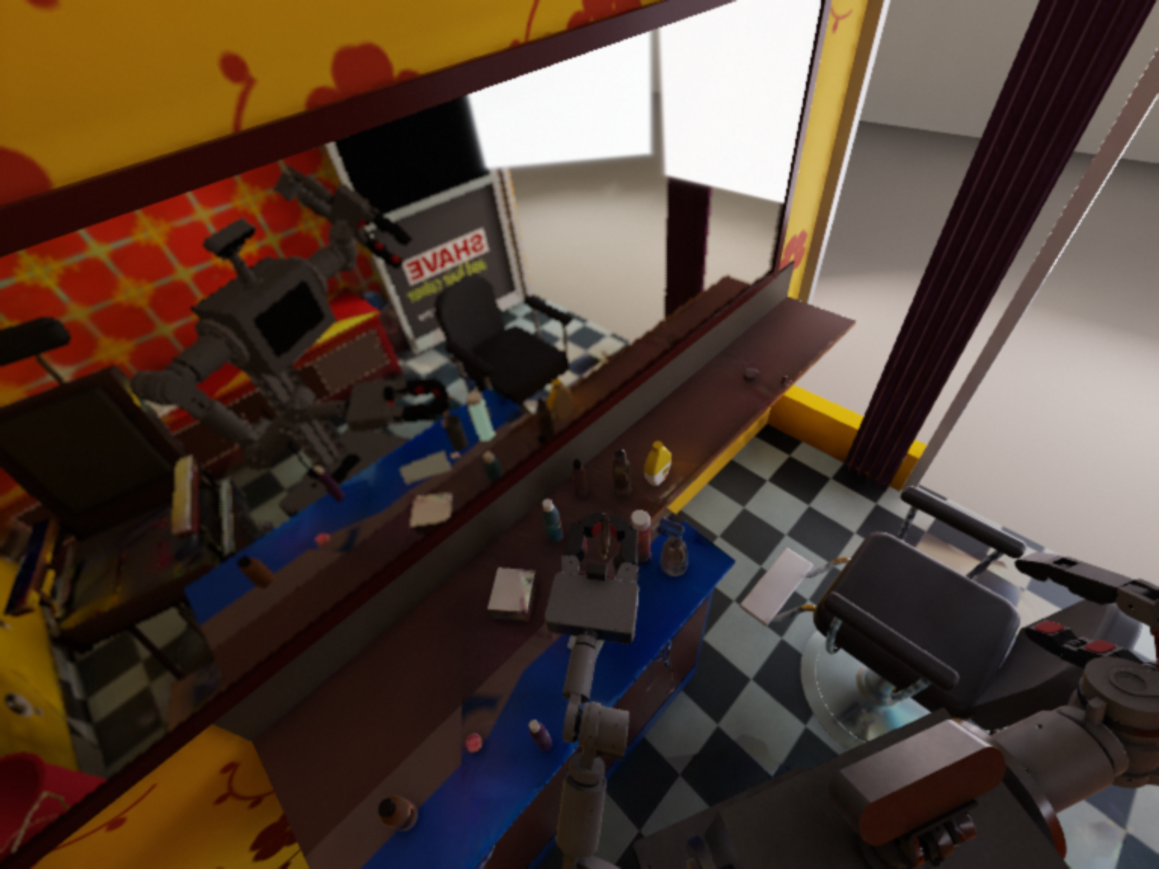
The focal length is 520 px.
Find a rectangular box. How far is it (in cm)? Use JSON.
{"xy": [522, 584], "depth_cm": 134.4}
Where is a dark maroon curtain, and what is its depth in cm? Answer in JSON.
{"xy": [1052, 70], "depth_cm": 131.3}
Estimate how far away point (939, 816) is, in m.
0.463
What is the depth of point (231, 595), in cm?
98.3
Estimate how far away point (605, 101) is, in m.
1.052
